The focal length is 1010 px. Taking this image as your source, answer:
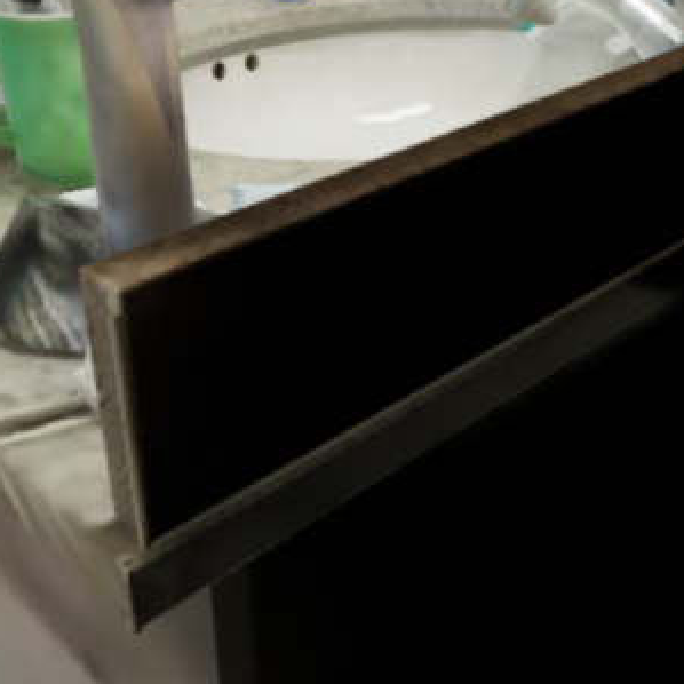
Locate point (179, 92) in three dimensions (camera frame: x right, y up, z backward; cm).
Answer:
(-5.0, 7.6, -31.5)

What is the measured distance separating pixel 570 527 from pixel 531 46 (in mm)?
519

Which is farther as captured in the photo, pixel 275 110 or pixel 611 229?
pixel 275 110

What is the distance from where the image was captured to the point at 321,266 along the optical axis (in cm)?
29.9

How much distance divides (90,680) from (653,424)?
0.311 metres

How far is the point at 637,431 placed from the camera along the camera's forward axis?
1.721ft

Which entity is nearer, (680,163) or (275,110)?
(680,163)

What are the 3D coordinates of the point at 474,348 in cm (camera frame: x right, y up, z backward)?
(4.8, -0.3, -37.8)

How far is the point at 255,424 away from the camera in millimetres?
304

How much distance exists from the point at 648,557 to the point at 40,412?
0.409 meters

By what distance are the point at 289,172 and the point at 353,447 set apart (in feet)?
0.794

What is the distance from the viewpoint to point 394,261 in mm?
323

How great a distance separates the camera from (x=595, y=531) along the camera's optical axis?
53.8 cm

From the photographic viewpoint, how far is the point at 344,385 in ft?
1.079

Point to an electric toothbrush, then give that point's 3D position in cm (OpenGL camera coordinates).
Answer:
[108,28], at (-6.6, 8.8, -29.2)

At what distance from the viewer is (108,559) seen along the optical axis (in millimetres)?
291

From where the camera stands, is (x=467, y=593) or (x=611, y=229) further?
(x=467, y=593)

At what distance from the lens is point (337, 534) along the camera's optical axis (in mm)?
363
